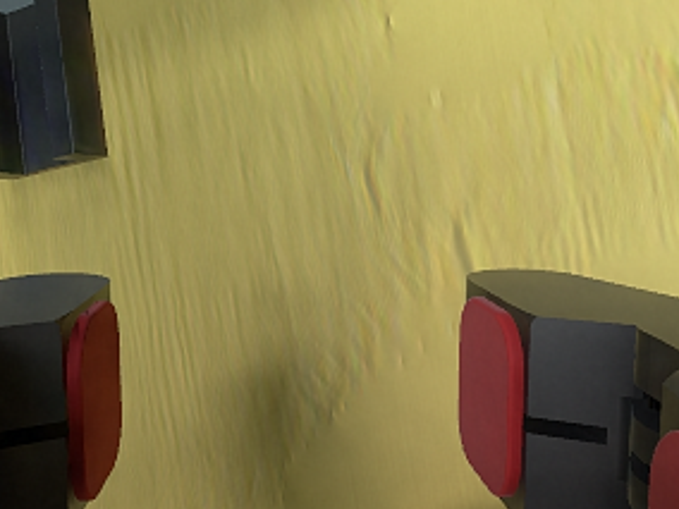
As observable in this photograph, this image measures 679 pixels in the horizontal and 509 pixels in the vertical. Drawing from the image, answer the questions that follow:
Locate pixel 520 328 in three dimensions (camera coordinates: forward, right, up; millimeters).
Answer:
(139, 31, -13)

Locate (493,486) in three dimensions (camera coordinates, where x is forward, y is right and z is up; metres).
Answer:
(0.147, 0.027, -0.042)

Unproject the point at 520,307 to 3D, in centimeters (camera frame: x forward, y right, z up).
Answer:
(14.1, 3.1, -0.9)

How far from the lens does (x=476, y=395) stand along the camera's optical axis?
6.13 inches

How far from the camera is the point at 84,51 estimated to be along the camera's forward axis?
315mm

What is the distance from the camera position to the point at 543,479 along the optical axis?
0.452ft

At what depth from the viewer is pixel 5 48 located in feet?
1.080

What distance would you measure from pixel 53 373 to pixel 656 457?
90mm

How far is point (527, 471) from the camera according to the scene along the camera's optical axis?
5.46 inches

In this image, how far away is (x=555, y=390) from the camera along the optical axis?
135 mm

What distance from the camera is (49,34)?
12.13 inches

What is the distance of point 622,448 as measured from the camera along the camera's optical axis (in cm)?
13.2

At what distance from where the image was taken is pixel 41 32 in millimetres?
310
